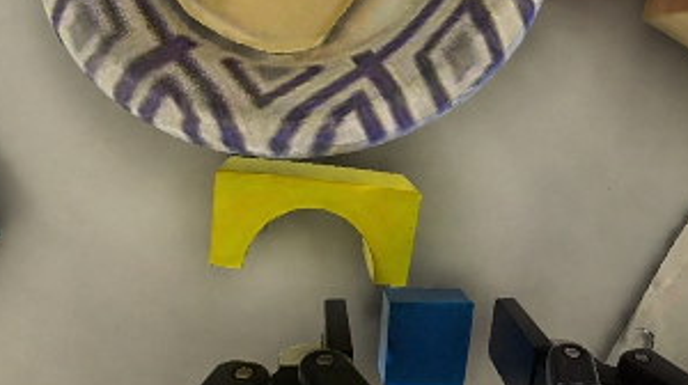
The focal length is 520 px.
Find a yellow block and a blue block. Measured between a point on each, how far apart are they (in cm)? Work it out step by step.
Yellow block: at (232, 223), depth ≈ 14.7 cm
Blue block: at (430, 349), depth ≈ 17.0 cm
Gap across the image ≈ 7.3 cm
Depth gap = 17.0 - 14.7 = 2.3 cm
Straight-line distance = √(gap across the image² + depth gap²) = √(7.3² + 2.3²) = 7.7 cm
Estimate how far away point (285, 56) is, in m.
0.158
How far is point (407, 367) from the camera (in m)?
0.172
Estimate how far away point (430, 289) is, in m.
0.180
